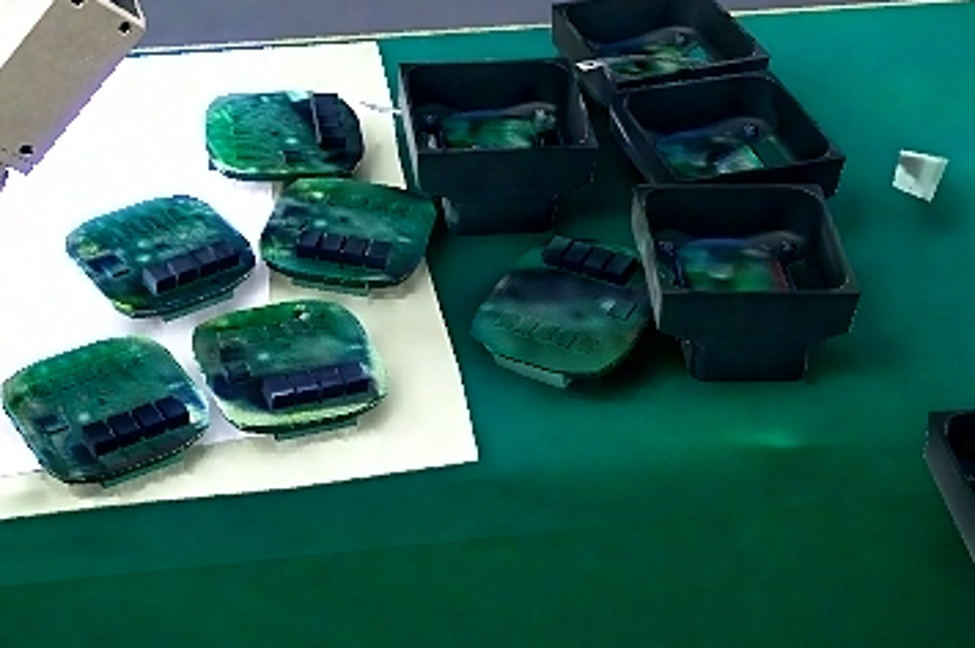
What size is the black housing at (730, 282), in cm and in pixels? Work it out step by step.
Physical size ≈ 9.4 cm
Edges: (648, 282), (856, 282)
Apparent size = 856 - 648 = 208 px
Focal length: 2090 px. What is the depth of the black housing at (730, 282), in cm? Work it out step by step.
Distance from the camera = focal length × physical size / apparent size = 2090 × 9.4 / 208 = 94.5 cm
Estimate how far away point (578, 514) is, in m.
0.892
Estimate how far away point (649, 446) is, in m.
0.930
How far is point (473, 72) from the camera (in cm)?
111.2
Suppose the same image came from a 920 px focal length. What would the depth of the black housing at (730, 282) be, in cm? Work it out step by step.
Distance from the camera = focal length × physical size / apparent size = 920 × 9.4 / 208 = 41.6 cm
